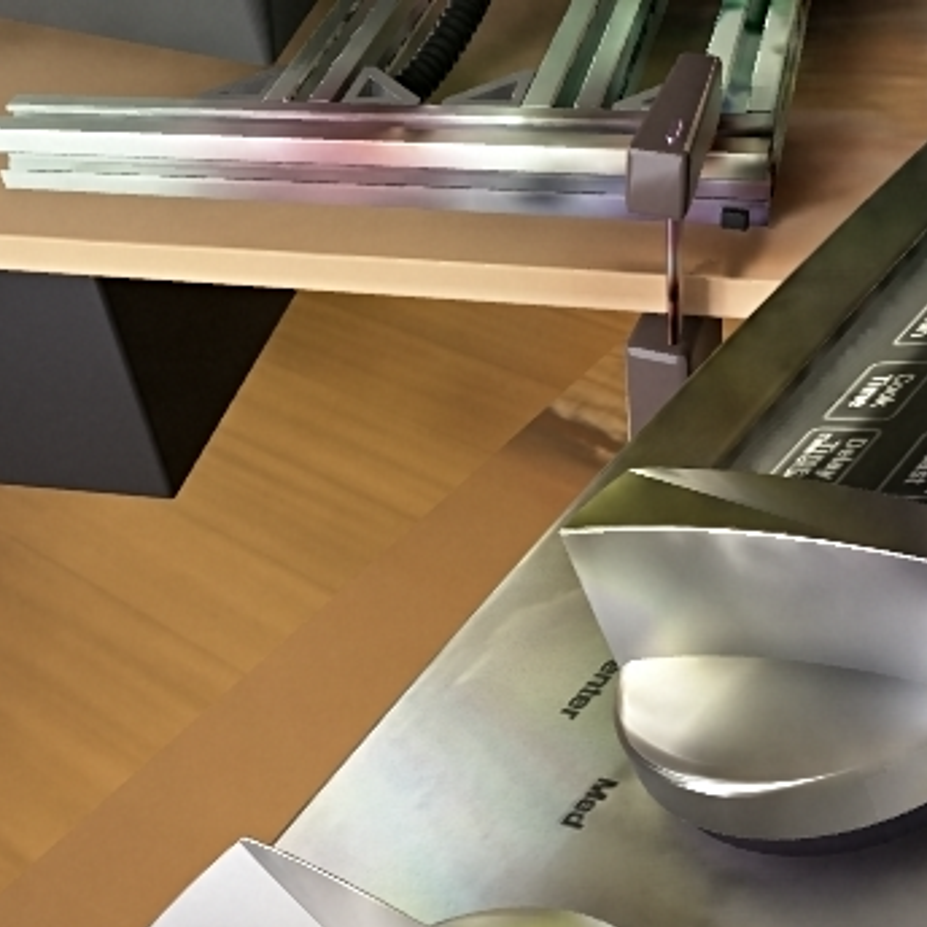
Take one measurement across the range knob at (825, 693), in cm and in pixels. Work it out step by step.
Real span ~ 4.5 cm
Endpoints: (763, 474), (870, 847)
Span in the image = sqrt((870 - 763)**2 + (847 - 474)**2) = 388 px
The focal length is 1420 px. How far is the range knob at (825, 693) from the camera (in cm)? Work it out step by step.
Distance from the camera = focal length * real span / span in the image = 1420 * 4.5 / 388 = 16.5 cm
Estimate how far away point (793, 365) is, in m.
0.28
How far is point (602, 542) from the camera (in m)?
0.18
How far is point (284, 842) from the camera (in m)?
0.21
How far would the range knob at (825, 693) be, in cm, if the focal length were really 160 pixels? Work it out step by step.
Distance from the camera = focal length * real span / span in the image = 160 * 4.5 / 388 = 1.9 cm
